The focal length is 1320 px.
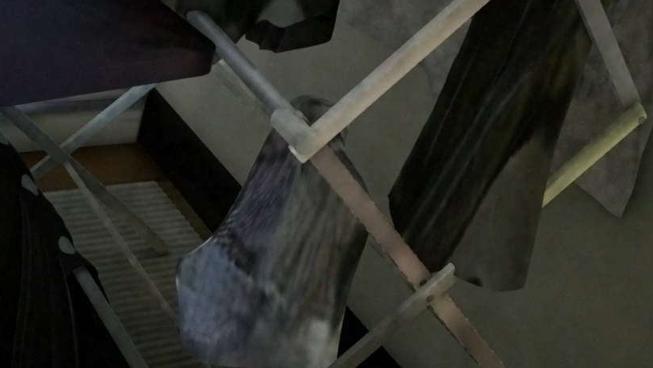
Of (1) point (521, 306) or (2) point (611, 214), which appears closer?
(2) point (611, 214)

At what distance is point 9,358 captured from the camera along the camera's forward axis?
1484 mm

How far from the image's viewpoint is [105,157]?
7.166 ft

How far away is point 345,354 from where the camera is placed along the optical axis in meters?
1.135

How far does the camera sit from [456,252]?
3.718 ft

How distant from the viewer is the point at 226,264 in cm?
138.9

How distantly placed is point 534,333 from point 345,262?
0.338 meters

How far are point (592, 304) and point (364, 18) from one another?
0.447 m

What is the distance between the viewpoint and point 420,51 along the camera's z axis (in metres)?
0.967

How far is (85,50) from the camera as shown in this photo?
849 mm

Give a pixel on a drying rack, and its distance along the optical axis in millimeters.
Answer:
(386, 239), 1092 millimeters

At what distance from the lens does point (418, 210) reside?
1218mm

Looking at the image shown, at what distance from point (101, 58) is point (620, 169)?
2.193 feet

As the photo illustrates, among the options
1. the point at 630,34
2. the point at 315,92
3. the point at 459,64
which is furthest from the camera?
the point at 315,92

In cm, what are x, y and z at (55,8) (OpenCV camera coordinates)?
(-18.3, -11.8, 89.0)

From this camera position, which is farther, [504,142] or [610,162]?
[610,162]

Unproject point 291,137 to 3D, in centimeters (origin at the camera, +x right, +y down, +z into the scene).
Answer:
(-2.6, -3.4, 95.8)

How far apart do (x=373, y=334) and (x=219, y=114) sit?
0.952 m
